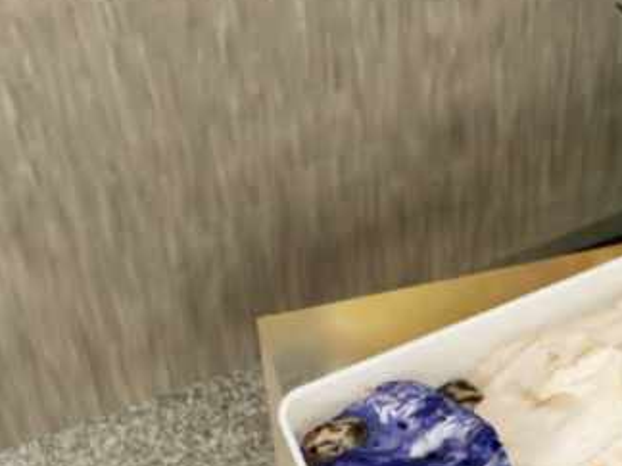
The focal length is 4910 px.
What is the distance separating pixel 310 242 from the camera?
16.288ft

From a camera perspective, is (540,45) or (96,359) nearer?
(540,45)

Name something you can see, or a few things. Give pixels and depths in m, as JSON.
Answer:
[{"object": "patterned cloth", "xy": [329, 447], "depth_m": 4.439}, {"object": "white basket", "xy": [605, 280], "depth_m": 4.473}]

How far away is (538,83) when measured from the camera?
473.8 centimetres

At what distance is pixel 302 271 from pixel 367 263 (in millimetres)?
87

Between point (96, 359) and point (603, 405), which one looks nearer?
point (603, 405)

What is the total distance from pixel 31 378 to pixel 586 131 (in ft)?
2.083

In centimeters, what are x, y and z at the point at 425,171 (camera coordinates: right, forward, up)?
(11.3, 487.6, 6.1)

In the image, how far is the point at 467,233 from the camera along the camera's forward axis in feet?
16.806

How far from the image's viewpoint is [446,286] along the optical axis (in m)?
4.609

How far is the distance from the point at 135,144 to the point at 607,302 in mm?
459

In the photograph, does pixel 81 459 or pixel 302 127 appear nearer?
pixel 302 127

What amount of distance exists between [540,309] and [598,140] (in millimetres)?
538

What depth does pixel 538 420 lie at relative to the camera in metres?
4.437

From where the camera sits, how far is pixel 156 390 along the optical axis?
17.291ft

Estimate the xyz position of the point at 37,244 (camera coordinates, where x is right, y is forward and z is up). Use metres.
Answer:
(-0.260, 4.672, -0.011)

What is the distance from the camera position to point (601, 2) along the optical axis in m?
4.579

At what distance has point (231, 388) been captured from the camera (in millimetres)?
5301
